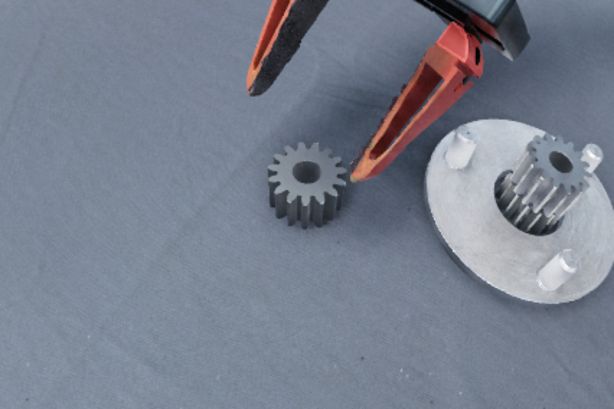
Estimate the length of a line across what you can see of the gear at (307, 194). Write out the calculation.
Physical size: about 4.2 cm
Edge pixels: (307, 149), (307, 227)
Size in pixels = 227 - 149 = 78 px
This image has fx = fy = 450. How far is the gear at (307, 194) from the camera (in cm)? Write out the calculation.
Depth = focal length * physical size / size in pixels = 450 * 4.2 / 78 = 24.2 cm
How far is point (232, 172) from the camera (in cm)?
26.0
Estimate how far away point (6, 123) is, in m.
0.263
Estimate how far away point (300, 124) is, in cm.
28.3
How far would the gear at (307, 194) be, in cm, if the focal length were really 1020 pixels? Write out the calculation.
Depth = focal length * physical size / size in pixels = 1020 * 4.2 / 78 = 54.9 cm
